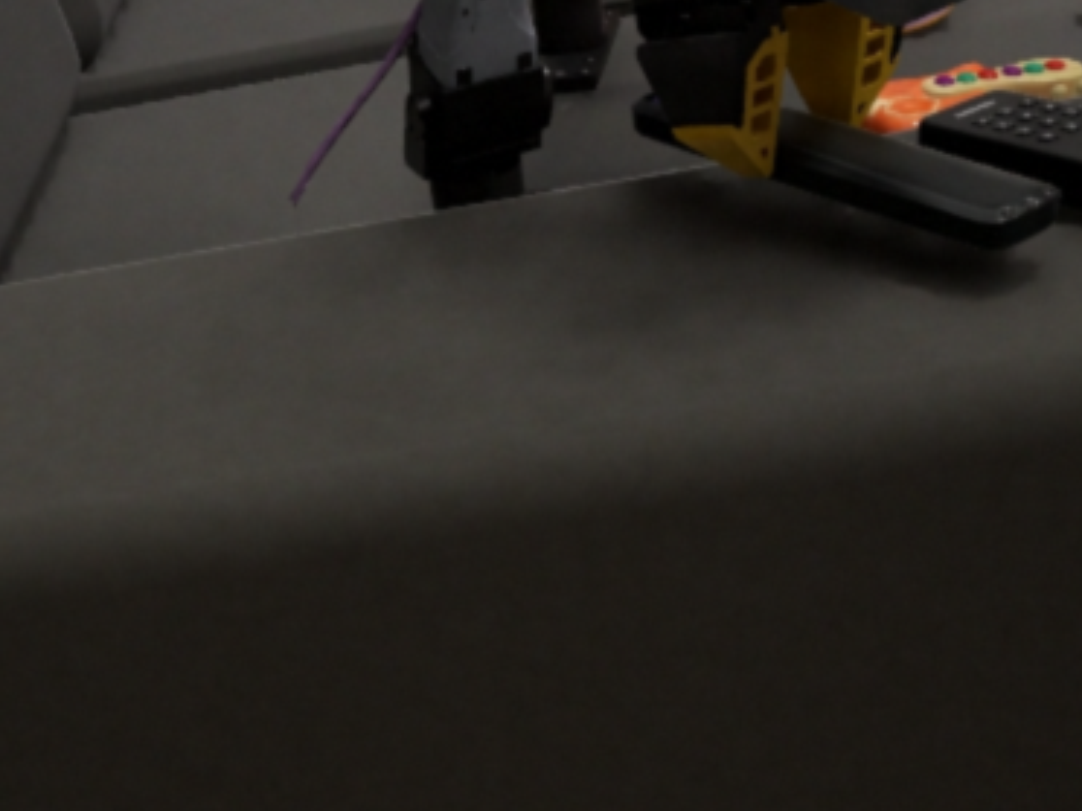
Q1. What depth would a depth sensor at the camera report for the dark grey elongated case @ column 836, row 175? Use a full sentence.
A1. Seen from the camera, the dark grey elongated case @ column 836, row 175 lies at a depth of 61.0 centimetres.

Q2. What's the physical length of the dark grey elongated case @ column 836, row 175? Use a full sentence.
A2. In the real world, the longest dimension of the dark grey elongated case @ column 836, row 175 is about 11.3 centimetres.

